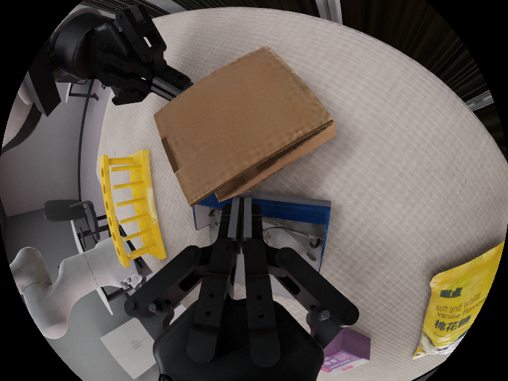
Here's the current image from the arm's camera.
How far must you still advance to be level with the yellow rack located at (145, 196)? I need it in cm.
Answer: 11.9
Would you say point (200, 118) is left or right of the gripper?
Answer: left
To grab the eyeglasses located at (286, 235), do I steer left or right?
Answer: right
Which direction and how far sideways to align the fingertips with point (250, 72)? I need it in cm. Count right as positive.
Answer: 0.6
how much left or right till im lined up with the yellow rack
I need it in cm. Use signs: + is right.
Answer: -19.6
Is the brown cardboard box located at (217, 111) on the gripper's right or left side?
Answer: left
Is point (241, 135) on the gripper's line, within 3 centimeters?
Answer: no
